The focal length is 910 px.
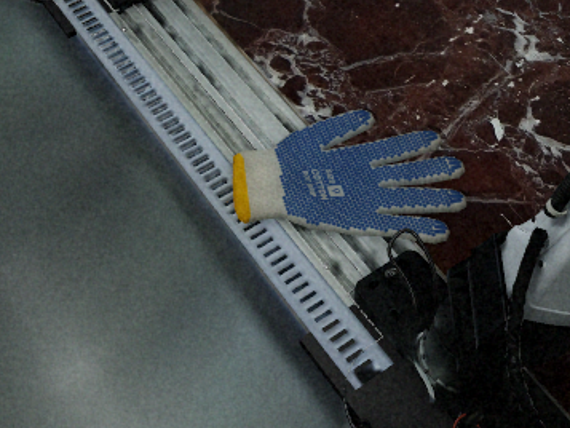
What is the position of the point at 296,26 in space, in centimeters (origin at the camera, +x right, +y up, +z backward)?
(1.2, 20.4, -97.5)

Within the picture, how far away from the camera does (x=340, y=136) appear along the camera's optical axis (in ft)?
2.93

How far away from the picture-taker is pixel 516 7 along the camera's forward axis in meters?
1.00

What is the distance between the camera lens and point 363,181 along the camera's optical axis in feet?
2.84

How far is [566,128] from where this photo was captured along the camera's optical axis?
91.4 centimetres

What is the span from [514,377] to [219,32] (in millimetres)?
517

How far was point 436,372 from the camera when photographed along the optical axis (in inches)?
29.30

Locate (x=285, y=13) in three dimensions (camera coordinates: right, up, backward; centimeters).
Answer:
(0.0, 22.0, -98.4)

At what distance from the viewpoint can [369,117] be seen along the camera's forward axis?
35.66 inches

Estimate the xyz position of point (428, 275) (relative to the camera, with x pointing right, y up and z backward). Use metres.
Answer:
(0.124, -0.052, -0.805)

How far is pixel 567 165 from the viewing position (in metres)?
0.89

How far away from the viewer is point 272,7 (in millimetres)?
989

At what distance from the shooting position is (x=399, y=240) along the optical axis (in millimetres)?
839
